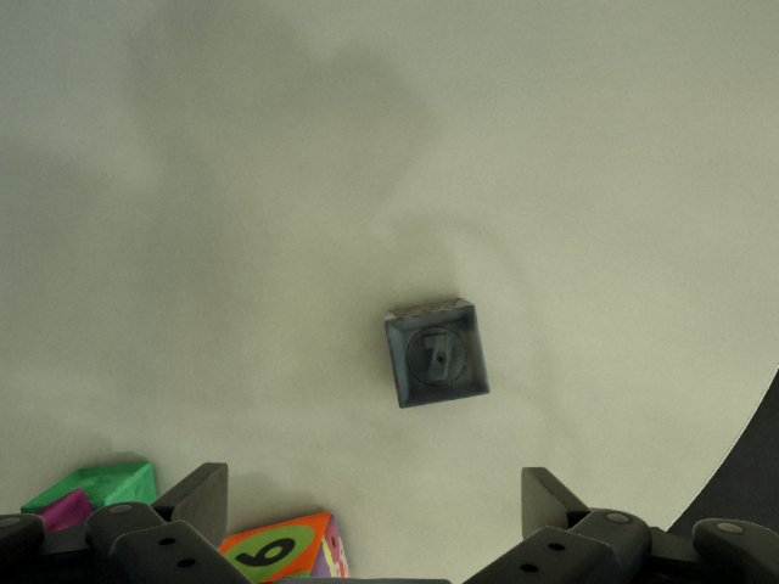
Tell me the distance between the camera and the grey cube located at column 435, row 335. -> Roughly 11.3 in
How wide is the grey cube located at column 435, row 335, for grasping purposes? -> Roughly 2.2 in
